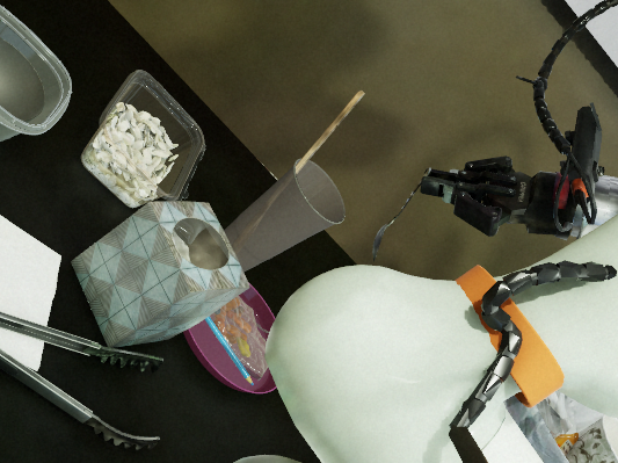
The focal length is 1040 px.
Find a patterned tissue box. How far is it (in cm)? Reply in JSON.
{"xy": [142, 267], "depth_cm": 111.7}
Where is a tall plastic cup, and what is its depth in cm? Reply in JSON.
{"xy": [295, 197], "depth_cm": 131.3}
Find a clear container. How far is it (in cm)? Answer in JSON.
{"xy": [140, 86], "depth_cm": 138.4}
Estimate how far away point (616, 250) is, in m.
0.590
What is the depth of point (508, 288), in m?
0.565
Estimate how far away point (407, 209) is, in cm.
165.0
